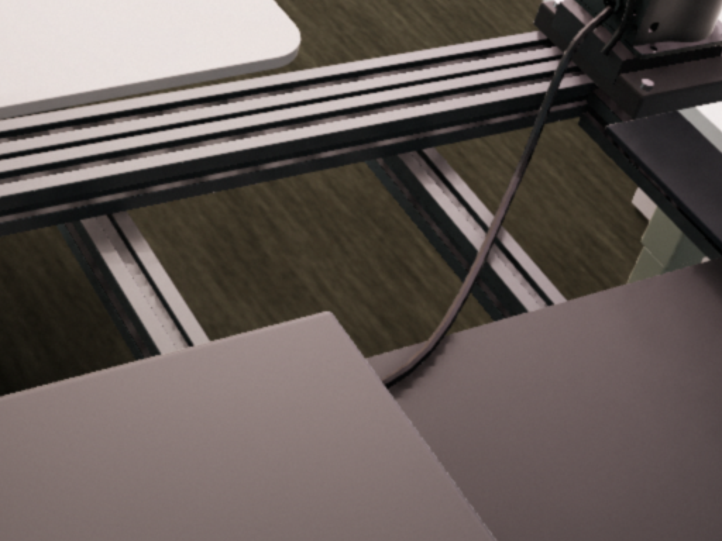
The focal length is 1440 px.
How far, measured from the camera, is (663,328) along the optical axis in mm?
857

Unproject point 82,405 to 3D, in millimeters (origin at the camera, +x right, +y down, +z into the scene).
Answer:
(-122, 59, 630)

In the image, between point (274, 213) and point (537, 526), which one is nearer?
point (537, 526)

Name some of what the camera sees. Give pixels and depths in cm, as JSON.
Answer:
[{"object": "cable", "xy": [450, 319], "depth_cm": 81.5}]

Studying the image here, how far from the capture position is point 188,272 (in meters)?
1.942

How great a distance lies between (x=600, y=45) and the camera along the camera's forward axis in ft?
3.208

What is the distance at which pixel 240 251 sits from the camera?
199.5cm

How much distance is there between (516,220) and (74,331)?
0.710 m

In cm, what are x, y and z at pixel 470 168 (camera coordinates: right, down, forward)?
(16.9, -15.9, 224.4)

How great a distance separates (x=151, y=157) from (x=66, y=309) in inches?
41.27

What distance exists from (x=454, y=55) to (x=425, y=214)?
125mm

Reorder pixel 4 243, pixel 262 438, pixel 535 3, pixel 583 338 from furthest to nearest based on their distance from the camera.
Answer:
1. pixel 535 3
2. pixel 4 243
3. pixel 583 338
4. pixel 262 438

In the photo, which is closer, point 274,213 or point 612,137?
point 612,137

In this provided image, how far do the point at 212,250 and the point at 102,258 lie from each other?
3.861 feet

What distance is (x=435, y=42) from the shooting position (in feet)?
8.148

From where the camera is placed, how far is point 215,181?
2.834 feet

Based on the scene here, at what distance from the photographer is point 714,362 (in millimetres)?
844

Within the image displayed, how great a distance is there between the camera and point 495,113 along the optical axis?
3.179 ft
